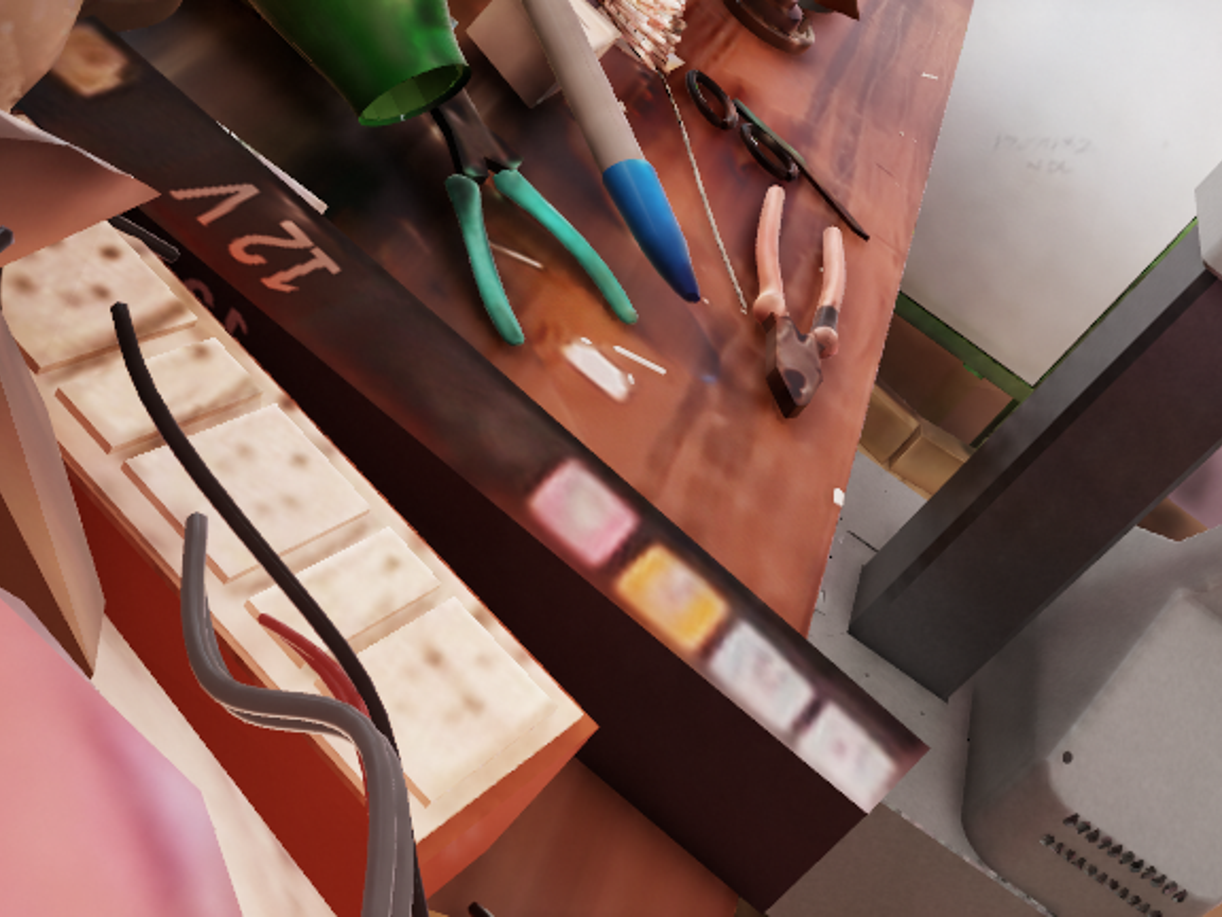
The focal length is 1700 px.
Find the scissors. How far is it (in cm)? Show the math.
Location: (752, 130)
Edges: (685, 78), (863, 228)
Span in pixels = √((863 - 685)² + (228 - 78)²) = 233 px
True span ≈ 13.2 cm
Distance = focal length · true span / span in pixels = 1700 · 13.2 / 233 = 96.3 cm
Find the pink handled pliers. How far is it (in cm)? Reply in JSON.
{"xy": [788, 359], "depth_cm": 79.0}
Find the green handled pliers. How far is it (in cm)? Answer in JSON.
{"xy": [472, 158], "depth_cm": 73.5}
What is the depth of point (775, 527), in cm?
70.7
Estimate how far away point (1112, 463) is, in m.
1.48
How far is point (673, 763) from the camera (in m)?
0.53
